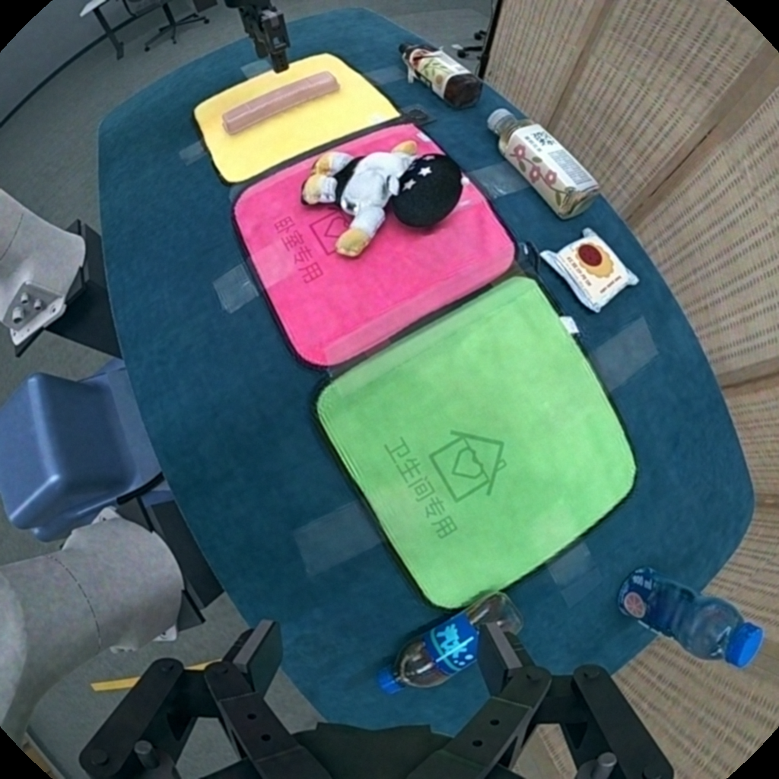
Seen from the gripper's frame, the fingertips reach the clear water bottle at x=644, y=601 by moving twenty-nine centimetres right, eleven centimetres down and sixteen centimetres forward.
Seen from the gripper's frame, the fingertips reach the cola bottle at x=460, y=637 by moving seven centimetres right, eleven centimetres down and sixteen centimetres forward.
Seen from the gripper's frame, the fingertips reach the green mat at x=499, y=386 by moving twelve centimetres right, fourteen centimetres up and twenty-two centimetres forward.
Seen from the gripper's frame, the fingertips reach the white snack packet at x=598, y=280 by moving twenty-six centimetres right, twenty-seven centimetres up and twenty-one centimetres forward.
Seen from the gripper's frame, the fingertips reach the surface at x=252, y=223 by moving seventeen centimetres left, thirty-five centimetres up and twenty-two centimetres forward.
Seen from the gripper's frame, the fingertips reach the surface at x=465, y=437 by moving eight centimetres right, nine centimetres up and twenty-two centimetres forward.
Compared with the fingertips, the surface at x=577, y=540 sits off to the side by twenty-one centimetres right.
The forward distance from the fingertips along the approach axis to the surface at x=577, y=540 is twenty-one centimetres.
